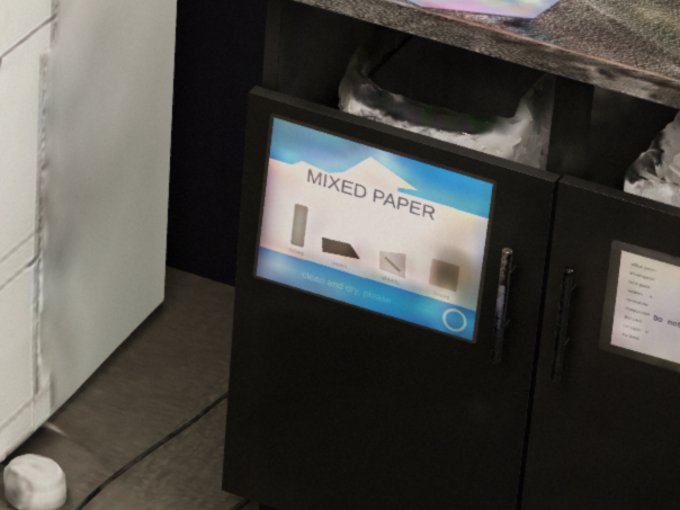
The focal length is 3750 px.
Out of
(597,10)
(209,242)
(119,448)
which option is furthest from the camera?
(209,242)

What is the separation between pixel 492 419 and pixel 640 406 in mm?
201

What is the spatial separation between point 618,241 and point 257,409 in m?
0.592

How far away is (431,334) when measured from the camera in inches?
179.26

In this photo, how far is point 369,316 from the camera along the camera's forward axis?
458.2 cm

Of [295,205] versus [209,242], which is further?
[209,242]

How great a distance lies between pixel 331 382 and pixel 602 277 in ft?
1.391

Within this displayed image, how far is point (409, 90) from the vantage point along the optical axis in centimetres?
471.1

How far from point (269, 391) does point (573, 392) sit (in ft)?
1.379

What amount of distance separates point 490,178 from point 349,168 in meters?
0.184

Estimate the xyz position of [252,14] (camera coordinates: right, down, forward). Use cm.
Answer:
(-12.1, -33.4, 520.3)

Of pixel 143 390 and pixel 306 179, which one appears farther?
pixel 143 390

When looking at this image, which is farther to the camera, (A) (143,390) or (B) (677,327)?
(A) (143,390)

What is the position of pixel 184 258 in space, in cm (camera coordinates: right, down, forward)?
(-22.6, 0.5, 544.9)

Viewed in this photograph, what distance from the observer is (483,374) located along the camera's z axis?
14.914 feet

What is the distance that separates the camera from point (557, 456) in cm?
455.3

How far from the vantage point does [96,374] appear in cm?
520.9

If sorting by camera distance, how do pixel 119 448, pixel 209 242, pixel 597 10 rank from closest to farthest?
pixel 597 10 → pixel 119 448 → pixel 209 242

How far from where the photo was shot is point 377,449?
4.669m

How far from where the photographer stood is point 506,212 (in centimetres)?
442.5

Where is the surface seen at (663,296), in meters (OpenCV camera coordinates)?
(0.377, 0.049, 4.380)

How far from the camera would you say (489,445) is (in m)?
4.590

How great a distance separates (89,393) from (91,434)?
0.100m
